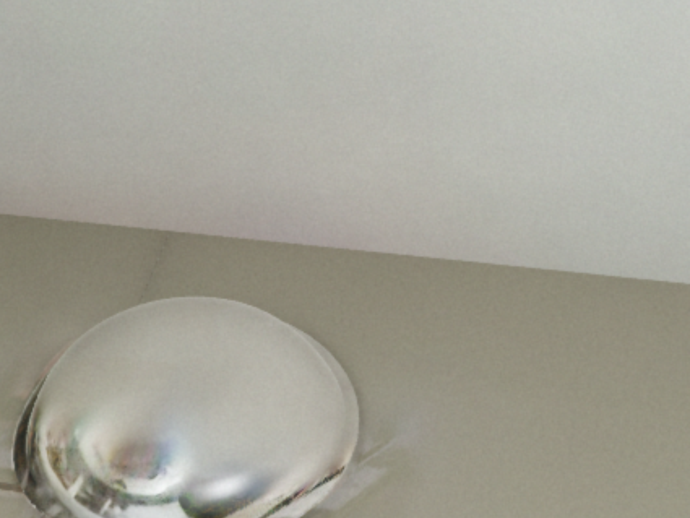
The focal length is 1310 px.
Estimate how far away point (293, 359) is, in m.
1.357
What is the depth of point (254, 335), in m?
1.369
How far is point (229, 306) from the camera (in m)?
1.416
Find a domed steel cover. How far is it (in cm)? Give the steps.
Location: (239, 439)
Opposite edges: (55, 365), (321, 498)
Span in the image = √((321 − 55)² + (498 − 365)²) = 297 px
True span ≈ 30.9 cm
Distance = focal length × true span / span in the image = 1310 × 30.9 / 297 = 136.3 cm
